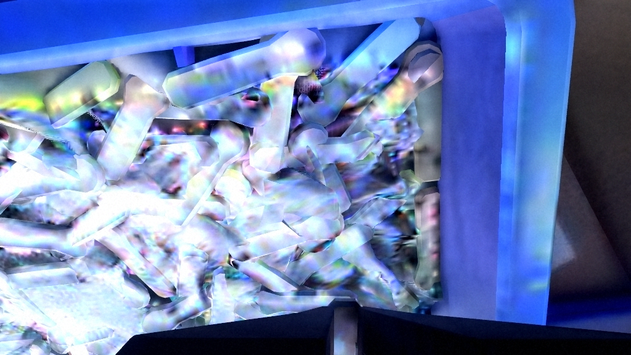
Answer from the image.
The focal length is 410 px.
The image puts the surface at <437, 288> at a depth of fourteen centimetres.
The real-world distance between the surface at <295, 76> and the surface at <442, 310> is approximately ten centimetres.
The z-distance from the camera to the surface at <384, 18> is ten centimetres.
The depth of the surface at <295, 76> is ten centimetres.
